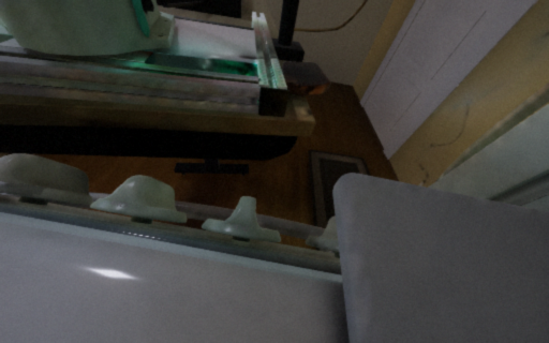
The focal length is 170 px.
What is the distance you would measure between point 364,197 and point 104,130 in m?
0.359

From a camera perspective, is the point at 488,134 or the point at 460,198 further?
the point at 488,134

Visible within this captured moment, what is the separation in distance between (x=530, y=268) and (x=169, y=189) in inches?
7.14

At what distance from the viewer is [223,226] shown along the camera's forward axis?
0.320ft

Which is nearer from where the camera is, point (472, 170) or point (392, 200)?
point (392, 200)

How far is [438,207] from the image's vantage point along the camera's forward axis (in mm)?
66

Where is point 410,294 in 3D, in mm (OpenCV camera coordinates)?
(36, 32, 46)

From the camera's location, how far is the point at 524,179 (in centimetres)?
21.3

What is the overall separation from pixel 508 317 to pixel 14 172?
0.716ft

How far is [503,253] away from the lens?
5.7cm

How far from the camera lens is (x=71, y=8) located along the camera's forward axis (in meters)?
0.171

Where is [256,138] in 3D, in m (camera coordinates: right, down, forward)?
(-0.031, -0.057, 0.304)

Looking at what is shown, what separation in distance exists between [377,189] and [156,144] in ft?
1.091

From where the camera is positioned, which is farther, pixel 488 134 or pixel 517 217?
pixel 488 134

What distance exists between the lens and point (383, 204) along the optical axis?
0.063 m

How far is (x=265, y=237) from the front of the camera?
100mm

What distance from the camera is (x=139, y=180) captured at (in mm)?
103
